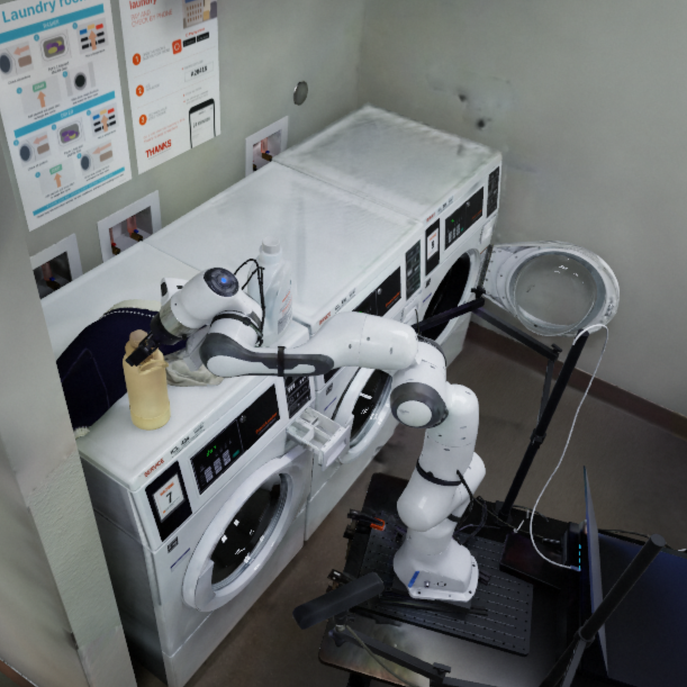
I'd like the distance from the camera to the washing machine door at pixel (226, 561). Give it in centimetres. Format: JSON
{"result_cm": 232}

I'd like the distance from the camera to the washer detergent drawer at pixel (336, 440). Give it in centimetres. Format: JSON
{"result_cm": 214}

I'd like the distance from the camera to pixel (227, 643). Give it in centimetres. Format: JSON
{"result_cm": 253}

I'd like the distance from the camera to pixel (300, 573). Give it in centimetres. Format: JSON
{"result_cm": 275}

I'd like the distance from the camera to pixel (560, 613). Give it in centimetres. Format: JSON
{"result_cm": 187}

